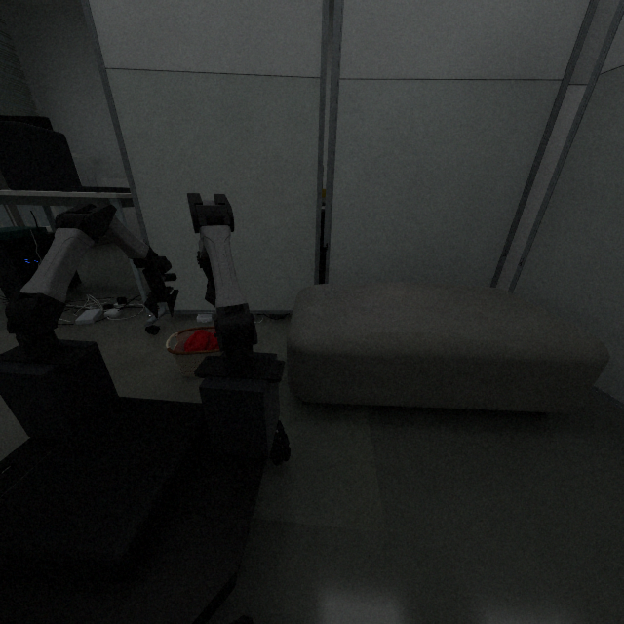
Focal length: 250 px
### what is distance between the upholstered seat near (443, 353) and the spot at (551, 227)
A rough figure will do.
approx. 0.96 m

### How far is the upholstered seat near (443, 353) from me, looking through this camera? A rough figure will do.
approx. 0.77 m

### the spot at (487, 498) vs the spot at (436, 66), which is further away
the spot at (436, 66)

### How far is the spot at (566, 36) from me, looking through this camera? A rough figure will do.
approx. 1.03 m

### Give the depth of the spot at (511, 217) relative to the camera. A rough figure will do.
approx. 1.33 m

